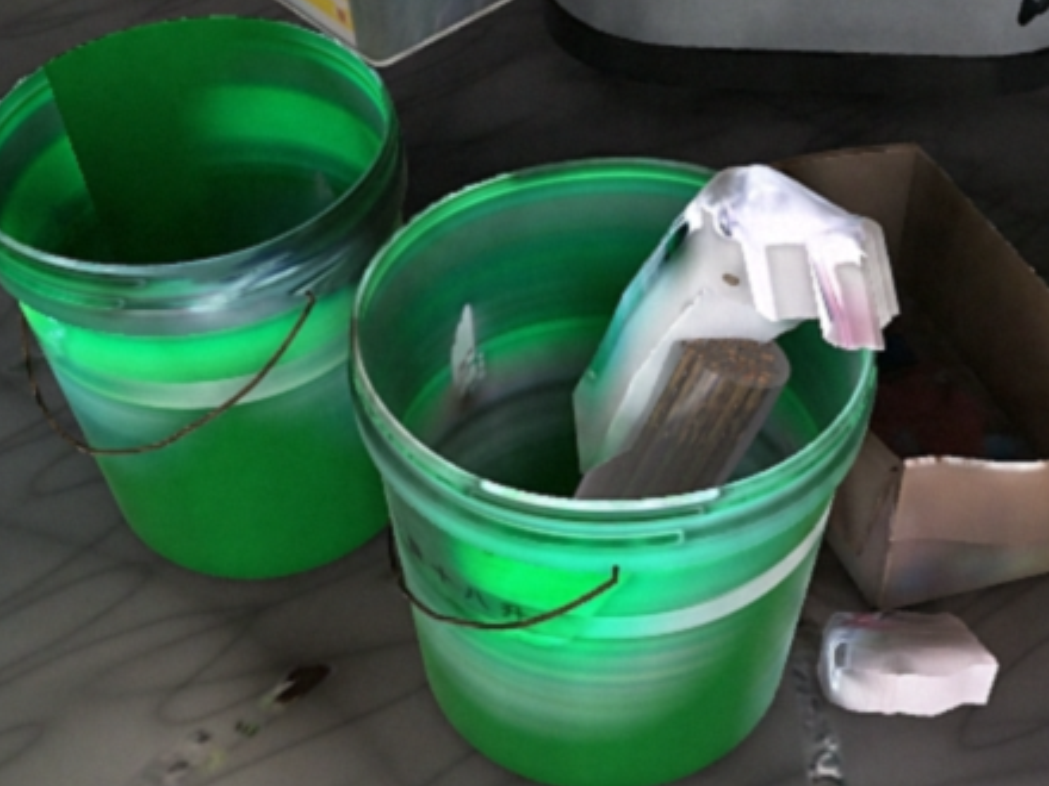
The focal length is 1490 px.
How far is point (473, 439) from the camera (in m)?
1.085
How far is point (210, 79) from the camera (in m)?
1.136
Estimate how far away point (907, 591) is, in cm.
109.4
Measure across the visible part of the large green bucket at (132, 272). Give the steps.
Physical size ≈ 41.1 cm
Opposite edges: (184, 19), (184, 566)
Apparent size = 566 − 19 = 547 px
